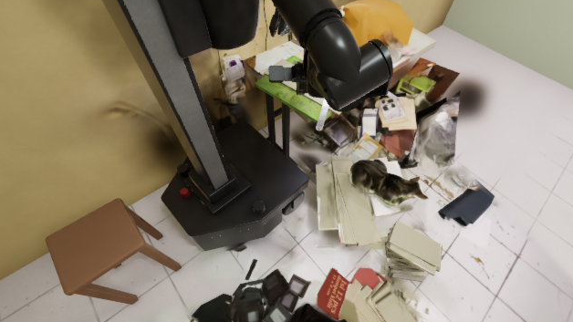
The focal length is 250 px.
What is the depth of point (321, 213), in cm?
132.1
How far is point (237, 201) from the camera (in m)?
1.229
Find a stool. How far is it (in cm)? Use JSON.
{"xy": [109, 236], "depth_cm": 96.1}
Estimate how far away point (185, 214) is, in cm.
116.5
